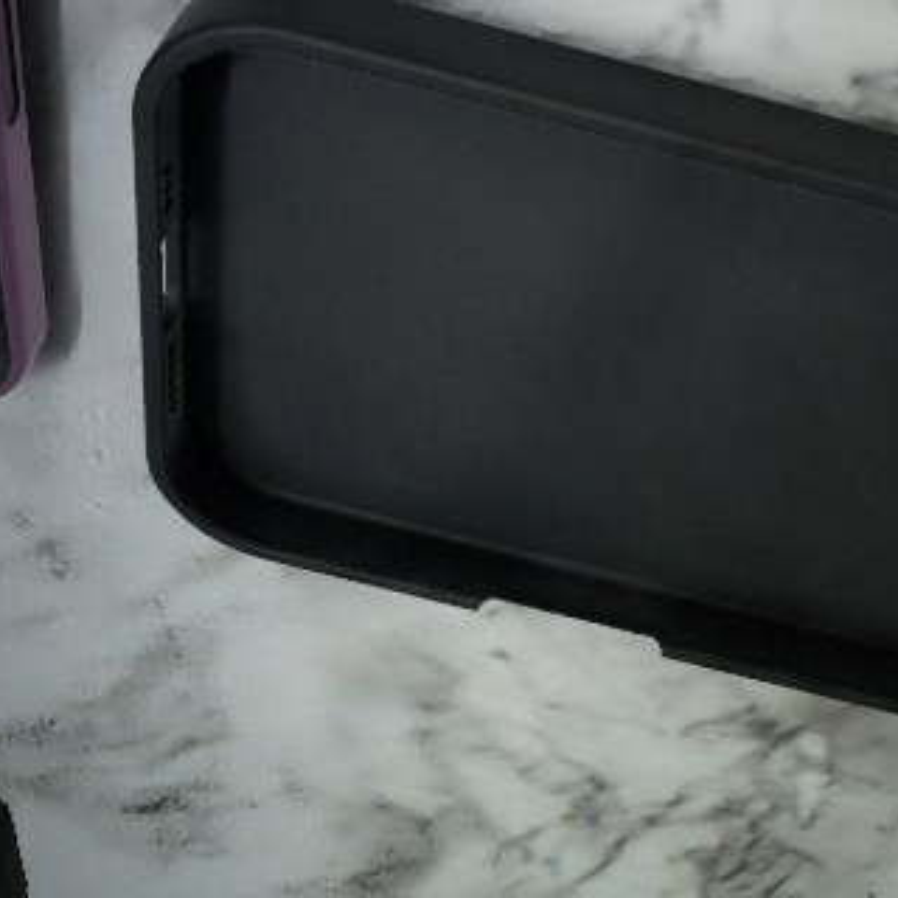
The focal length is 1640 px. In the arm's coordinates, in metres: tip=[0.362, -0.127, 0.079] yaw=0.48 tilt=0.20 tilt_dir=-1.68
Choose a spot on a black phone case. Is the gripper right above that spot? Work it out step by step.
Black phone case: at (461, 290)
Spot straight below the gripper: (680, 306)
Error right in the picture ≈ -0.023 m
Error up in the picture ≈ -0.001 m
Picture right, in the arm's axes = (cos(yaw), sin(yaw)) = (cos(0.48), sin(0.48)) = (0.887, 0.462)
Picture up, in the arm's axes = (-sin(yaw), cos(yaw)) = (-0.462, 0.887)
Move = error right × picture right + error up × picture up = -0.023 × (0.887, 0.462) + (-0.001) × (-0.462, 0.887) = (-0.020, -0.012) m
New position = tip + move = (0.362, -0.127) + (-0.020, -0.012) = (0.342, -0.139) m
Length of the move = √((-0.020)² + (-0.012)²) = 0.023 m
Lined up (within 0.02 m)? 0.023 ≥ 0.02, so no
